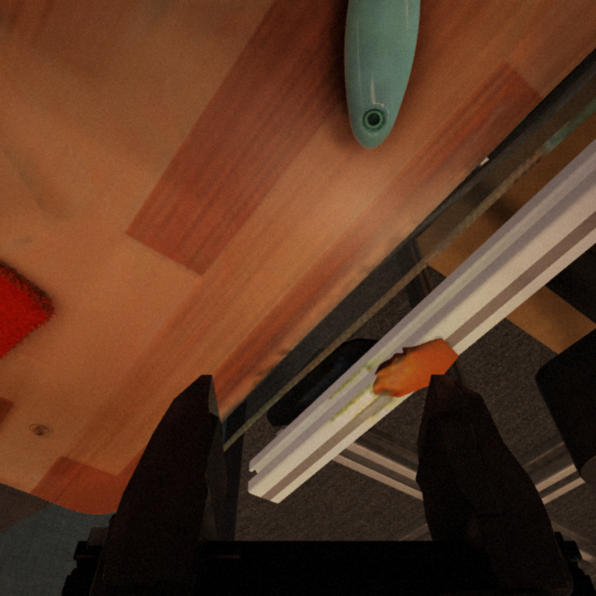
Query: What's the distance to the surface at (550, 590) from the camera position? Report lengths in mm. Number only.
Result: 91
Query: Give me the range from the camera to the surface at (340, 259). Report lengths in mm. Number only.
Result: 193
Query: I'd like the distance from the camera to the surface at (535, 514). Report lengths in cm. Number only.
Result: 10
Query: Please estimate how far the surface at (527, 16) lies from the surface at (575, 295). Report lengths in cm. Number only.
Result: 53
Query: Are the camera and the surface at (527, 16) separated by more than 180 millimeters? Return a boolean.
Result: false
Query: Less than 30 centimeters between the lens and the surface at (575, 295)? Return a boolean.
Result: false
